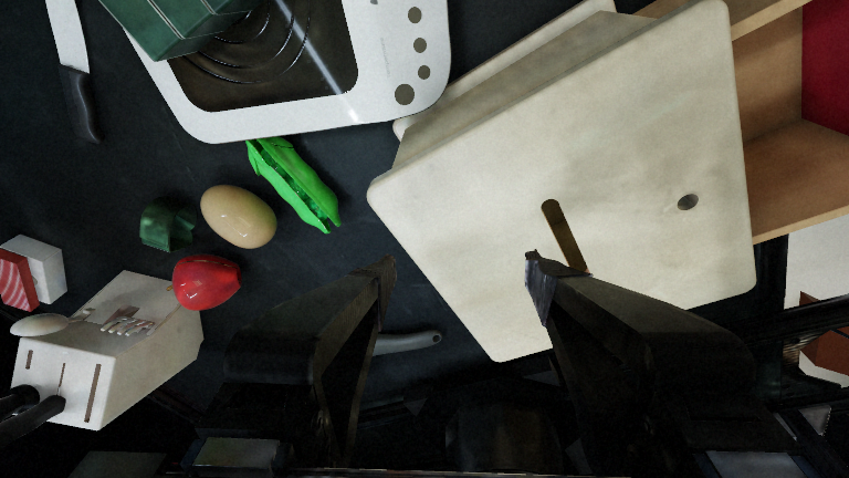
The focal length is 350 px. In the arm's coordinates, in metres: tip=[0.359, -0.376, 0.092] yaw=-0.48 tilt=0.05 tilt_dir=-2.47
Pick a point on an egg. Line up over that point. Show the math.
Egg: pixel (228, 203)
Going straight down, the gripper lands at: (457, 229)
Gap right in the image: about -0.173 m
Gap up in the image: about -0.032 m, ignoring height (the point only appears above the landing spot because of the viewpoint)
Image right, in the arm's axes = (cos(yaw), sin(yaw)) = (cos(-0.48), sin(-0.48)) = (0.887, -0.462)
Image up, in the arm's axes = (-sin(yaw), cos(yaw)) = (0.462, 0.887)
Move = gap right * image right + gap up * image up = -0.173 * (0.887, -0.462) + (-0.032) * (0.462, 0.887) = (-0.168, 0.052) m
Target = tip + move = (0.359, -0.376) + (-0.168, 0.052) = (0.191, -0.324) m
Distance to move = sqrt((-0.168)^2 + 0.052^2) = 0.176 m
Lined up already (within 0.02 m)? 0.176 >= 0.02, so no
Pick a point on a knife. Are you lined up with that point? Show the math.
Knife: pixel (64, 12)
Going straight down, the gripper lands at: (457, 229)
Gap right in the image: about -0.250 m
Gap up in the image: about 0.090 m
Image right, in the arm's axes = (cos(yaw), sin(yaw)) = (cos(-0.48), sin(-0.48)) = (0.887, -0.462)
Image up, in the arm's axes = (-sin(yaw), cos(yaw)) = (0.462, 0.887)
Move = gap right * image right + gap up * image up = -0.250 * (0.887, -0.462) + 0.090 * (0.462, 0.887) = (-0.180, 0.195) m
Target = tip + move = (0.359, -0.376) + (-0.180, 0.195) = (0.179, -0.181) m
Distance to move = sqrt((-0.180)^2 + 0.195^2) = 0.265 m
Lined up (within 0.02 m)? 0.265 >= 0.02, so no
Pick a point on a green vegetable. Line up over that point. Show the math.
Green vegetable: pixel (278, 183)
Going straight down, the gripper lands at: (457, 229)
Gap right in the image: about -0.134 m
Gap up in the image: about -0.019 m, ignoring height (the point only appears above the landing spot because of the viewpoint)
Image right, in the arm's axes = (cos(yaw), sin(yaw)) = (cos(-0.48), sin(-0.48)) = (0.887, -0.462)
Image up, in the arm's axes = (-sin(yaw), cos(yaw)) = (0.462, 0.887)
Move = gap right * image right + gap up * image up = -0.134 * (0.887, -0.462) + (-0.019) * (0.462, 0.887) = (-0.128, 0.045) m
Target = tip + move = (0.359, -0.376) + (-0.128, 0.045) = (0.231, -0.331) m
Distance to move = sqrt((-0.128)^2 + 0.045^2) = 0.136 m
Lined up already (within 0.02 m)? 0.136 >= 0.02, so no
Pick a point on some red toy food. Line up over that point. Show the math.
Red toy food: pixel (216, 278)
Going straight down, the gripper lands at: (457, 229)
Gap right in the image: about -0.212 m
Gap up in the image: about -0.110 m
Image right, in the arm's axes = (cos(yaw), sin(yaw)) = (cos(-0.48), sin(-0.48)) = (0.887, -0.462)
Image up, in the arm's axes = (-sin(yaw), cos(yaw)) = (0.462, 0.887)
Move = gap right * image right + gap up * image up = -0.212 * (0.887, -0.462) + (-0.110) * (0.462, 0.887) = (-0.239, 0.000) m
Target = tip + move = (0.359, -0.376) + (-0.239, 0.000) = (0.120, -0.376) m
Distance to move = sqrt((-0.239)^2 + 0.000^2) = 0.239 m
Lined up already (within 0.02 m)? 0.239 >= 0.02, so no
